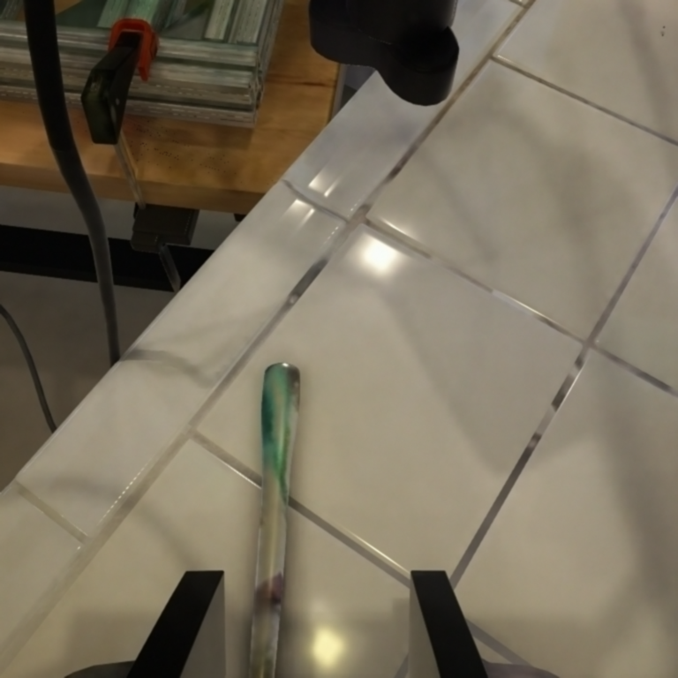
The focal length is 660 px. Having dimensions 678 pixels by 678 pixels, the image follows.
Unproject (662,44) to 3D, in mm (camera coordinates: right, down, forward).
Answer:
(155, -141, 319)

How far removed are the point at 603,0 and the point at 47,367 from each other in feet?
3.79

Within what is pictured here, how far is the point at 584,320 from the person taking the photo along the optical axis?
0.26 metres

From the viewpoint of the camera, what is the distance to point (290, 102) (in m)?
0.47

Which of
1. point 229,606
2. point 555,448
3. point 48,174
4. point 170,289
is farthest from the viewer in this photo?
point 170,289

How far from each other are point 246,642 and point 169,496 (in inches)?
2.14

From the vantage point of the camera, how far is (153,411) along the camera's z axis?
0.793 feet

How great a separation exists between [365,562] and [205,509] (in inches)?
2.25

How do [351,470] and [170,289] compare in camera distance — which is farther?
[170,289]

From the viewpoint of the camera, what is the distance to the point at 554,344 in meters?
0.25

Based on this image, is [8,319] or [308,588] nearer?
[308,588]

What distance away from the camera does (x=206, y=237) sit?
1.36 m

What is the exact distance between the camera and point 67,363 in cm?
124.2

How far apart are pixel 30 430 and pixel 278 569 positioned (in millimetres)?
1117

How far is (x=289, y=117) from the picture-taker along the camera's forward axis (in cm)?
46.3

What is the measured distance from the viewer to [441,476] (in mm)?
231

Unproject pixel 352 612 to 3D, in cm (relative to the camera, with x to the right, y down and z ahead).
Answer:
(0.4, 8.8, 21.3)

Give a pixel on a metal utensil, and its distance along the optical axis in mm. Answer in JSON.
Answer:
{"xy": [277, 380], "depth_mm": 242}
